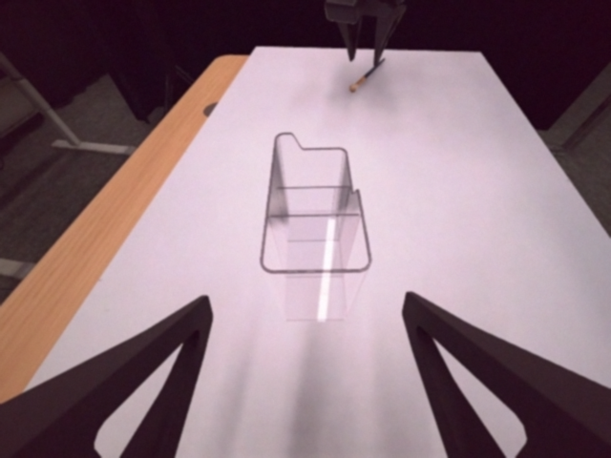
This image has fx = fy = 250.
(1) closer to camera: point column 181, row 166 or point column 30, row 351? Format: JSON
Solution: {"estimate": "point column 30, row 351"}
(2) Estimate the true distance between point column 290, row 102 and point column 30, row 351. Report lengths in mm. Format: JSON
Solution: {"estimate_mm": 446}
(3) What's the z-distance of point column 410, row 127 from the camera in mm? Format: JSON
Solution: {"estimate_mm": 375}
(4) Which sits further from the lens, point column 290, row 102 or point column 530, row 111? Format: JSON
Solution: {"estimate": "point column 530, row 111"}
